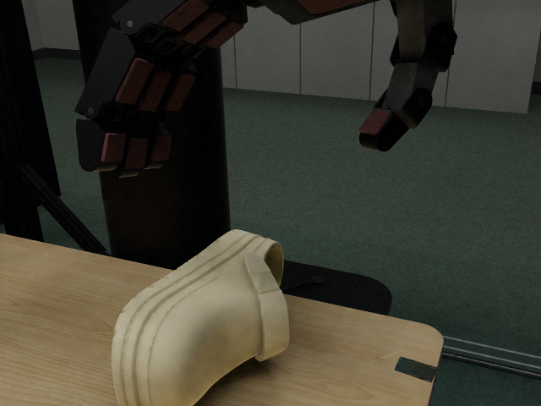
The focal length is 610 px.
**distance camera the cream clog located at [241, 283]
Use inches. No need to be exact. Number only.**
21

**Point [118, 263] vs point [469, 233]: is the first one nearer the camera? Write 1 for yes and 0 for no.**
1

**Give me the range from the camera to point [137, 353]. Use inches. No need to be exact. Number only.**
18

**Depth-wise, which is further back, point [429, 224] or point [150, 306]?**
point [429, 224]

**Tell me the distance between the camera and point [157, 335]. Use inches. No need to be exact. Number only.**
18

